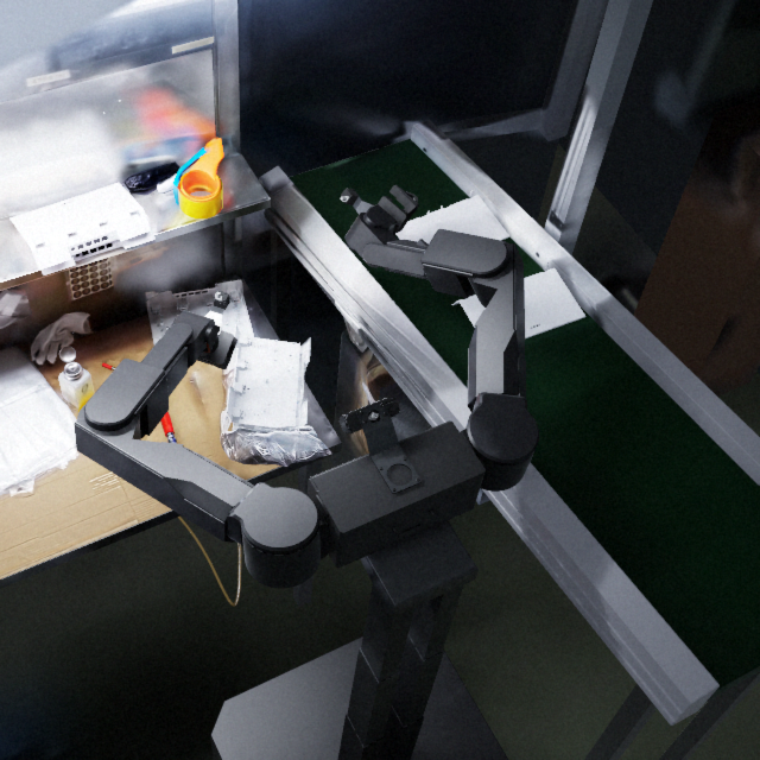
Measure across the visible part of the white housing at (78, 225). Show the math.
Real size ≈ 22.6 cm
Edges: (27, 243), (140, 205)
Size in the image = √((140 - 27)² + (243 - 205)²) = 119 px
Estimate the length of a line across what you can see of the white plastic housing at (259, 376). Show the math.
Real size ≈ 13.9 cm
Edges: (234, 374), (297, 380)
Size in the image = √((297 - 234)² + (380 - 374)²) = 63 px
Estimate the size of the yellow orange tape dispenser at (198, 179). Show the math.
Real size ≈ 14.0 cm
Edges: (198, 152), (198, 218)
Size in the image = 218 - 152 = 66 px
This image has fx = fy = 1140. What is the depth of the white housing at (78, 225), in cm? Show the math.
Distance = focal length × real size / size in the image = 1140 × 22.6 / 119 = 216.5 cm
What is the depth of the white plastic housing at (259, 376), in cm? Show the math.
Distance = focal length × real size / size in the image = 1140 × 13.9 / 63 = 251.5 cm
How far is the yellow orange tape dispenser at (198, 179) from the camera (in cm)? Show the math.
Distance = focal length × real size / size in the image = 1140 × 14.0 / 66 = 241.8 cm
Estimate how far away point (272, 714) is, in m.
2.72
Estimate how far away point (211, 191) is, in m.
2.33
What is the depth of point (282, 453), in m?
2.39
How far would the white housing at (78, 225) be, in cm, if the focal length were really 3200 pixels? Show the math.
Distance = focal length × real size / size in the image = 3200 × 22.6 / 119 = 607.7 cm
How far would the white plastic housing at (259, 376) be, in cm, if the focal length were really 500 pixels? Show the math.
Distance = focal length × real size / size in the image = 500 × 13.9 / 63 = 110.3 cm
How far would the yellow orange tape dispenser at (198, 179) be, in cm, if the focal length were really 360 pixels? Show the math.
Distance = focal length × real size / size in the image = 360 × 14.0 / 66 = 76.4 cm
